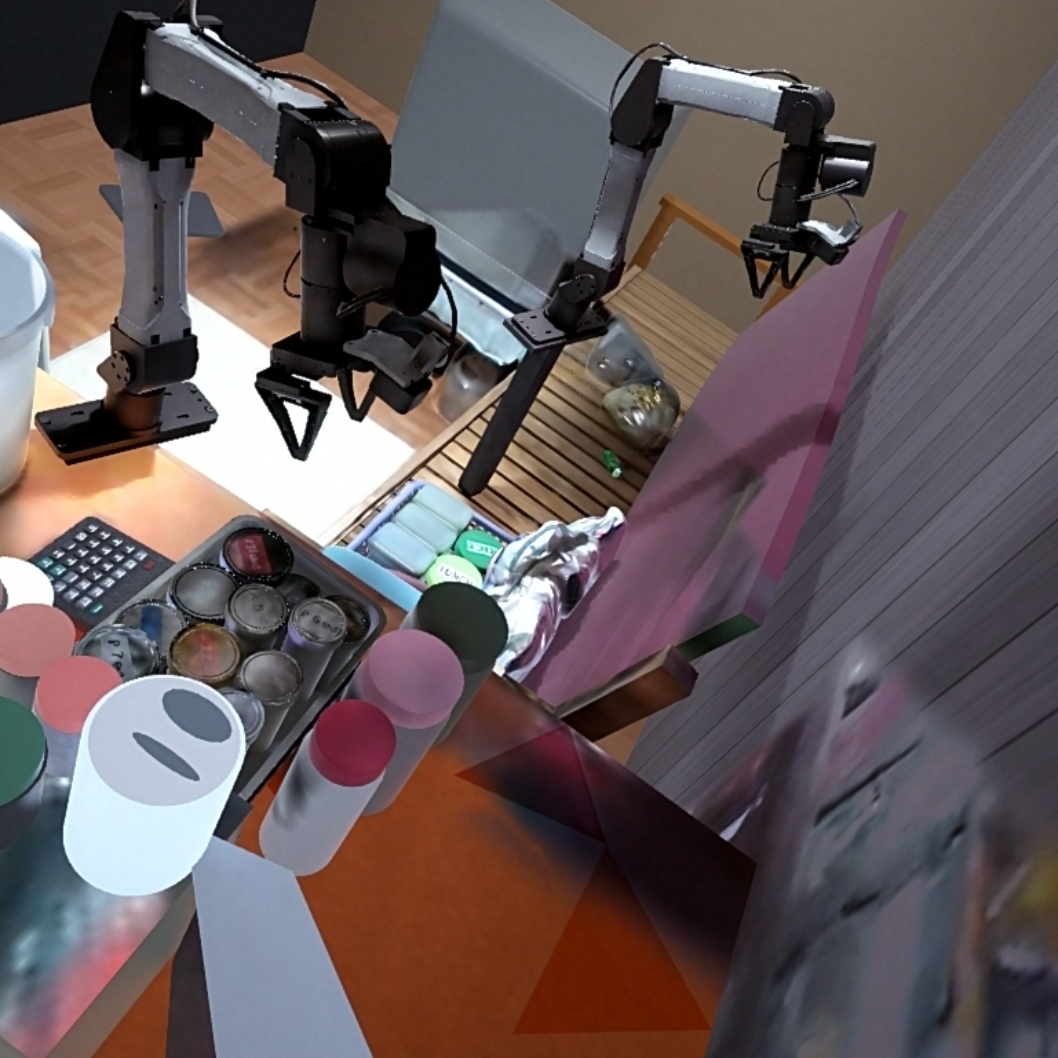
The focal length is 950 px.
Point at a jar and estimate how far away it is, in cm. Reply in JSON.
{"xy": [303, 802], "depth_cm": 78.2}
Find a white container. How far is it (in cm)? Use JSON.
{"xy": [163, 744], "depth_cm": 55.2}
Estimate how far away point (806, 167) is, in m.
1.345
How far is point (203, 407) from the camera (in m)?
1.182
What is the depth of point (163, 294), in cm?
98.4
